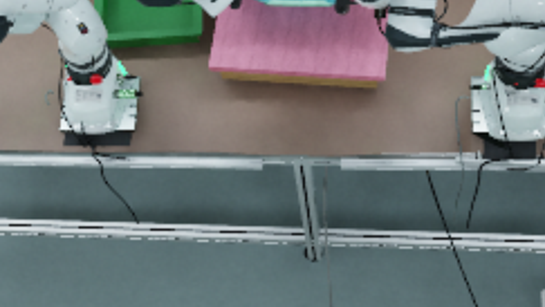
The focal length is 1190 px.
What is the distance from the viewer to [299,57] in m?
2.984

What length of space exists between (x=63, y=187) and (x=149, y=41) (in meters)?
0.881

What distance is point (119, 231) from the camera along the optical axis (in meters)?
3.553

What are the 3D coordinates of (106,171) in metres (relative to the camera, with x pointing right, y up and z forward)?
(-0.539, -0.059, 3.840)

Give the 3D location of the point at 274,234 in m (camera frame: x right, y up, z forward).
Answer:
(0.006, -0.237, 3.511)

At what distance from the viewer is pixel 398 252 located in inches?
143.14

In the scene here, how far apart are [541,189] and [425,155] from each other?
2.847 feet

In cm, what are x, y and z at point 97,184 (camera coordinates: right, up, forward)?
(-56.6, -10.2, 382.1)

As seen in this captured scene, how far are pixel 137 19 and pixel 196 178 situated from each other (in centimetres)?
76.7

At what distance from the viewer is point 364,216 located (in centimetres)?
369.6

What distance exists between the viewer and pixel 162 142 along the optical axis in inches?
118.83

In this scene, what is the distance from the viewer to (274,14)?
3.047m

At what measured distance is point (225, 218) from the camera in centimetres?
373.1

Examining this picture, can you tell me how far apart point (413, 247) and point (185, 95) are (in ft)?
2.834

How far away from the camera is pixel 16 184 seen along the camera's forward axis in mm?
3845

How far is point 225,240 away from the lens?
3539mm
